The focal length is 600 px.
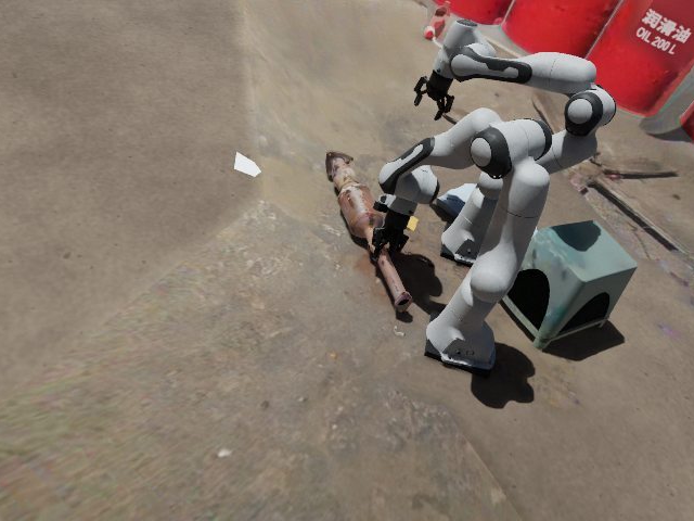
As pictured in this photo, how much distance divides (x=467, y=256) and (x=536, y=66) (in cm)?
67.5

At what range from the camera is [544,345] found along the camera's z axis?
1.922 metres

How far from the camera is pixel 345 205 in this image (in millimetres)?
2024

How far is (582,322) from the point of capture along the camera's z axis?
78.31 inches

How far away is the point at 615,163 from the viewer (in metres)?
2.986

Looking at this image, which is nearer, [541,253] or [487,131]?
[487,131]

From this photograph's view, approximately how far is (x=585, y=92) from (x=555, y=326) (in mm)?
705

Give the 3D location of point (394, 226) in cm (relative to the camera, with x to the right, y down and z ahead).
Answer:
(14.7, -10.6, 186.3)

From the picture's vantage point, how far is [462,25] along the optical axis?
1.846 meters

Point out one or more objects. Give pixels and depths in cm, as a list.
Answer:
- rusty brown pipe [358, 206]: 198.6 cm
- green plastic stool [566, 265]: 180.1 cm

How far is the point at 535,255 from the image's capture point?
1.883 m

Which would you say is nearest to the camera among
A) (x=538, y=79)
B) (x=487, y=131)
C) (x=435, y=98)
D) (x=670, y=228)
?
(x=487, y=131)

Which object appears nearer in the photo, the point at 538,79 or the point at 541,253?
the point at 538,79

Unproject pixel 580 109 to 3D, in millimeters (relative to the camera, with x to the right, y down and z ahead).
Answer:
(641, -415, 1633)

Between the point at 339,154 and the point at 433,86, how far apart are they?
0.405 meters

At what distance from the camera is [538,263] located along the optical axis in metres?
1.876

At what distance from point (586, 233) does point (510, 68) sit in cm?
59.6

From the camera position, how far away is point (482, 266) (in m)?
1.505
